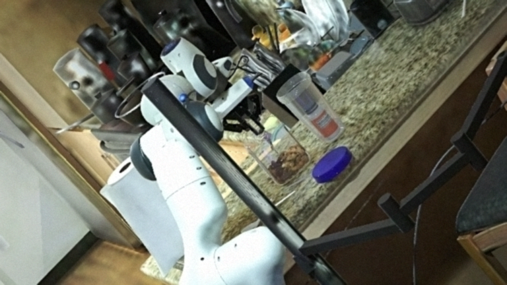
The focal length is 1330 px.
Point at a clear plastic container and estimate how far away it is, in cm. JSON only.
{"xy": [302, 101], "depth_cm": 341.8}
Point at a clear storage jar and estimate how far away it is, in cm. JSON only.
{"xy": [290, 157], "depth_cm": 345.1}
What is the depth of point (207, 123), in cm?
283.5
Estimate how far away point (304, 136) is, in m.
3.667
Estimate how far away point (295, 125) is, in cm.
379.5
